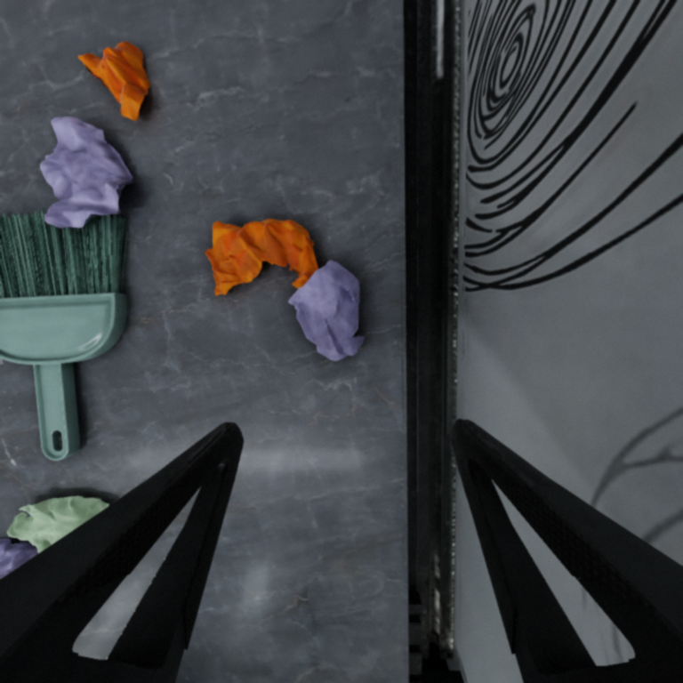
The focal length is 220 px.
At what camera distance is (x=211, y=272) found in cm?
17.7

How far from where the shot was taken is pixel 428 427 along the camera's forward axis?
214 mm

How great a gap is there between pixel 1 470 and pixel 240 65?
1.279ft

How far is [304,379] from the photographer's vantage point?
179mm

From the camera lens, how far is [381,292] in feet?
0.57

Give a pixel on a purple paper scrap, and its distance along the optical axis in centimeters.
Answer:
(331, 332), 15.7 centimeters

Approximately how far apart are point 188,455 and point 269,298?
0.13 m

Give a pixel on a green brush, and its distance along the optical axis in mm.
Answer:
[55, 318], 172 mm

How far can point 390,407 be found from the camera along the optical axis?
179mm

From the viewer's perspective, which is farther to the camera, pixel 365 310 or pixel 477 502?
pixel 365 310

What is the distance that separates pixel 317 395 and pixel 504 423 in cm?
13.6

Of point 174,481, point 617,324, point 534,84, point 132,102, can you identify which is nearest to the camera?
point 174,481

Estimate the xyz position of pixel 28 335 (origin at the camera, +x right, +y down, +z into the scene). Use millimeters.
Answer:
(-246, -5, 173)

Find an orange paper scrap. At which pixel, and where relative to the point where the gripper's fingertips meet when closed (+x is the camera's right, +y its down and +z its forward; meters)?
(248,241), offset (-0.067, -0.111, 0.056)

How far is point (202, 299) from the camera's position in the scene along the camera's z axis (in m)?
0.18

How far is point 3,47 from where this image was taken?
0.17 m

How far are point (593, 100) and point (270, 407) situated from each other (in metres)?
0.25

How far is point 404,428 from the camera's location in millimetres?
179

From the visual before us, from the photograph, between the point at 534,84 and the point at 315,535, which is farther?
the point at 315,535

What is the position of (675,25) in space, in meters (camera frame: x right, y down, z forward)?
(0.110, -0.104, 0.072)
